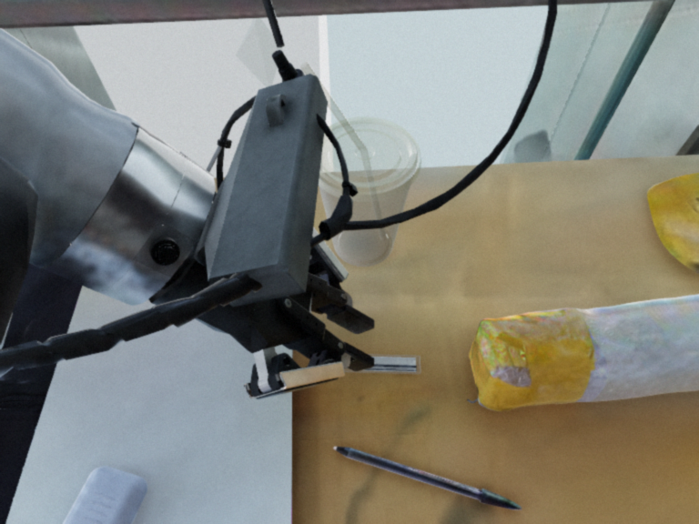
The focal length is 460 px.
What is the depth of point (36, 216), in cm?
18.7
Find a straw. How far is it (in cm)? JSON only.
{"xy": [349, 128], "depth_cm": 36.9}
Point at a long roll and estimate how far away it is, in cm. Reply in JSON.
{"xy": [606, 362], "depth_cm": 34.4}
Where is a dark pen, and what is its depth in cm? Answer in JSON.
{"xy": [466, 491], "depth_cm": 34.0}
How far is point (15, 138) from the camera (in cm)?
18.1
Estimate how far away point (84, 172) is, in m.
0.199
